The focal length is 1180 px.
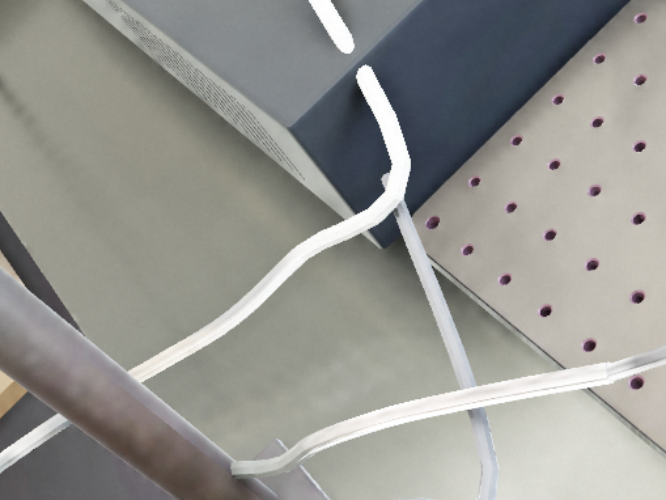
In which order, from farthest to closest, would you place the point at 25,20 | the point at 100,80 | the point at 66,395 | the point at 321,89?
the point at 25,20
the point at 100,80
the point at 321,89
the point at 66,395

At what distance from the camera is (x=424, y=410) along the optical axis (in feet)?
1.27

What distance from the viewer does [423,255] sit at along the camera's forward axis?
446mm

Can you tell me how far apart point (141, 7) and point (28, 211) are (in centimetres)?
16.7

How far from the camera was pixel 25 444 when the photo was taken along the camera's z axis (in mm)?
526

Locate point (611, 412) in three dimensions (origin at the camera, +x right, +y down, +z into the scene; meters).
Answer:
(0.100, 0.059, 0.425)

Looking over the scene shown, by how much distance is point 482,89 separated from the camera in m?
0.52

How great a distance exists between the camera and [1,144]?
75.1 centimetres

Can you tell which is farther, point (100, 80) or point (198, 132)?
point (100, 80)

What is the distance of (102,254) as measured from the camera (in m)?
0.64

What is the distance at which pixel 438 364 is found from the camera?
48.1 cm

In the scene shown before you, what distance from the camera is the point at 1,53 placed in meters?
0.82

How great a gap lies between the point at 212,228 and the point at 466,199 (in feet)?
0.50

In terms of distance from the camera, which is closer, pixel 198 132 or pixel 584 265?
pixel 584 265

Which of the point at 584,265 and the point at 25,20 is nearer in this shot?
the point at 584,265

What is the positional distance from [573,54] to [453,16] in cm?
7.5

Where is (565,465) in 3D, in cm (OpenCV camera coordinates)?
(8.4, 7.8, 42.7)

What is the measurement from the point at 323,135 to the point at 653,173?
0.13 m

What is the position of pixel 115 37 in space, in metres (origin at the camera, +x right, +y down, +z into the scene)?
(-0.137, -0.134, 0.754)

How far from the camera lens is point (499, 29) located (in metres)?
0.51

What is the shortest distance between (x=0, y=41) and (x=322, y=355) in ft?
1.42

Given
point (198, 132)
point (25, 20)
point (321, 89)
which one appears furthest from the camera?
point (25, 20)

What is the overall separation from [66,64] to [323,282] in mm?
311
